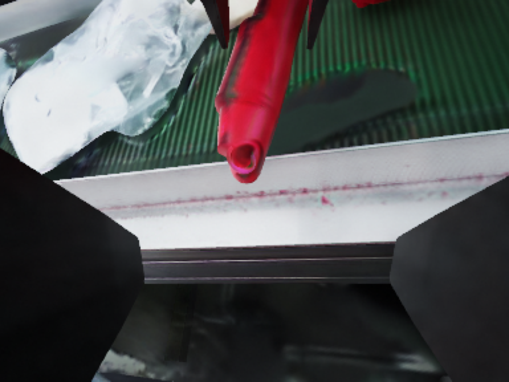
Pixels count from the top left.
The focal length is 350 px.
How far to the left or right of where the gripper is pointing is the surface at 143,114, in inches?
left by 4 in

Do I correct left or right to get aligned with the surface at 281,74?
right

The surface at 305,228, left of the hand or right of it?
right

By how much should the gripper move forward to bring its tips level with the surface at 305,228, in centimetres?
about 12 cm

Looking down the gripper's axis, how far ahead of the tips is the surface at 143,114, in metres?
about 0.24 m

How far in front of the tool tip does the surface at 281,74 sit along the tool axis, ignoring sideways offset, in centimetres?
about 11 cm

